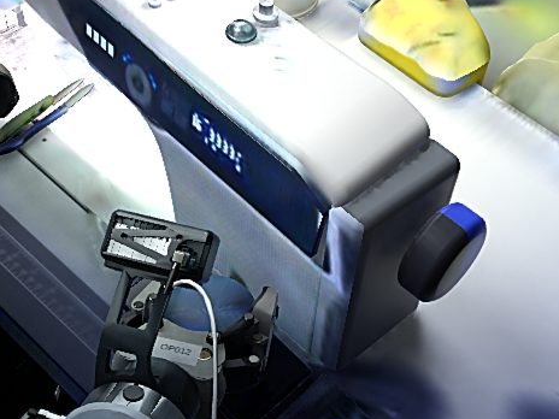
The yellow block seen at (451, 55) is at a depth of 94.5 centimeters.
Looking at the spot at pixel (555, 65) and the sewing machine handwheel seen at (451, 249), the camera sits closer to the sewing machine handwheel seen at (451, 249).
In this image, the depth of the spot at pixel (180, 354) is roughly 62.9 centimeters.
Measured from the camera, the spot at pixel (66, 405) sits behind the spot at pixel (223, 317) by 75.1 centimeters.
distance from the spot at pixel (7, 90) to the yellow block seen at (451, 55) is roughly 43.8 centimeters
